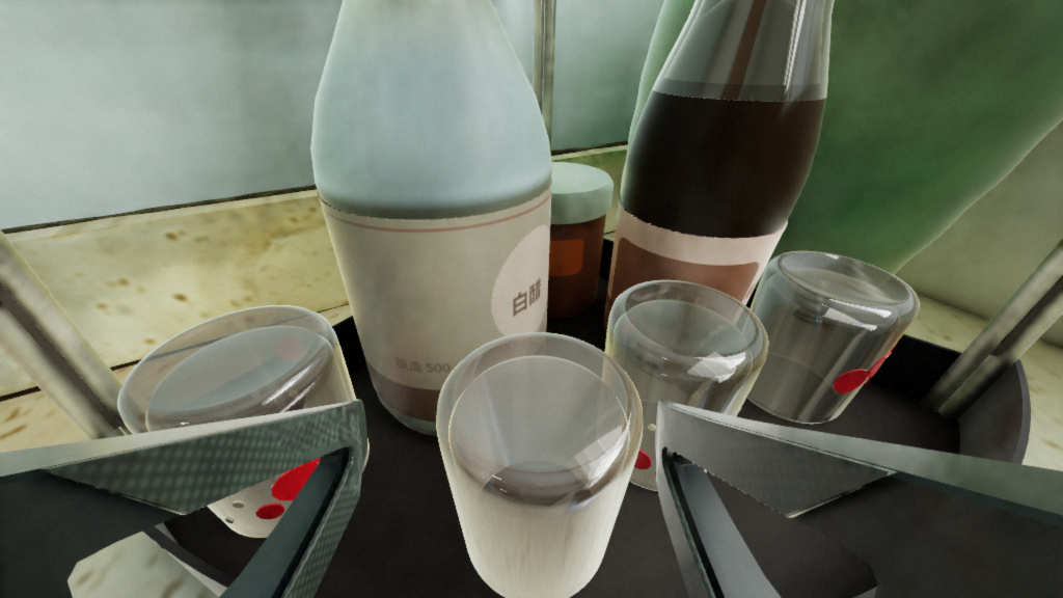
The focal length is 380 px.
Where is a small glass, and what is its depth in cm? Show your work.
Pixel: (518, 463)
Endpoints: (444, 465), (634, 465)
Size in the image = 634 - 444 = 190 px
Physical size ~ 4.4 cm
Distance from the camera = focal length * physical size / size in the image = 380 * 4.4 / 190 = 8.8 cm
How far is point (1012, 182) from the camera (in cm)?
24.1
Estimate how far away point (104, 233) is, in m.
0.189
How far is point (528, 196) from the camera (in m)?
0.123
